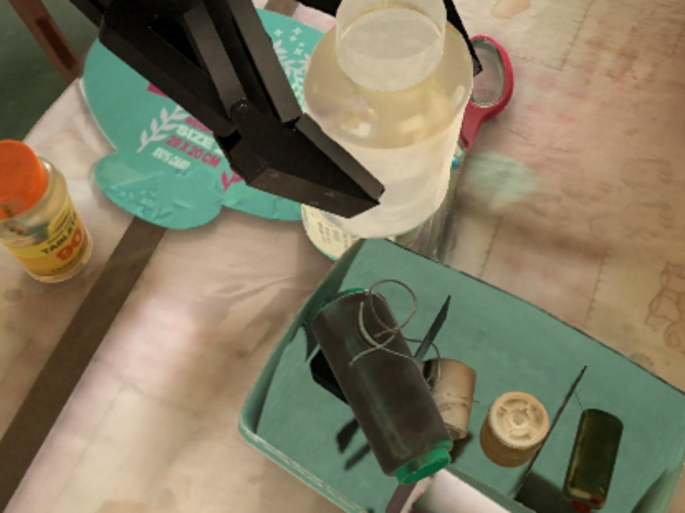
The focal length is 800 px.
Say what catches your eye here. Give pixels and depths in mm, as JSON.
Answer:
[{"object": "large black thread cone", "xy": [383, 378], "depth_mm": 449}, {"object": "translucent bottle", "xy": [361, 83], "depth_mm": 250}, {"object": "green thread spool", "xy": [584, 462], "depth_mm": 476}, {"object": "beige thread spool", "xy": [455, 383], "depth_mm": 488}, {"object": "ruler", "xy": [68, 368], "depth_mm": 544}]

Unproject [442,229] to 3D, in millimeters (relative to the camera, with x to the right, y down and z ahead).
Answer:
(71, -19, 571)

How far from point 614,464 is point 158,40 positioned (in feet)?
1.222

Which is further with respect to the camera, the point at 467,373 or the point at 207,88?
the point at 467,373

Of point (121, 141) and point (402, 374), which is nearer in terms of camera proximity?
point (402, 374)

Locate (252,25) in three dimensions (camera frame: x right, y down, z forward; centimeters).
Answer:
(-2.9, -7.4, 25.9)

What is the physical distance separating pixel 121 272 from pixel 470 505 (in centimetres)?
29.0

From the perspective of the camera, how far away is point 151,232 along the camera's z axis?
23.12 inches

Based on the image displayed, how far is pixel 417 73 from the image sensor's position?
247mm

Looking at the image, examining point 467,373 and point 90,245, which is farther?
point 90,245

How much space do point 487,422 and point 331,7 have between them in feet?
0.896

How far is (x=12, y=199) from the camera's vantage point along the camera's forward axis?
0.478 meters

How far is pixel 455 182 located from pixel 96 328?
0.899 feet

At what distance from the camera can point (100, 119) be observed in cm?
63.2

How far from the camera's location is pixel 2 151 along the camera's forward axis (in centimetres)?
49.3

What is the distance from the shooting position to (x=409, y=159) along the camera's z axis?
26.9cm

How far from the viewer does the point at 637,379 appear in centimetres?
47.0

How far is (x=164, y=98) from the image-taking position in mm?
638
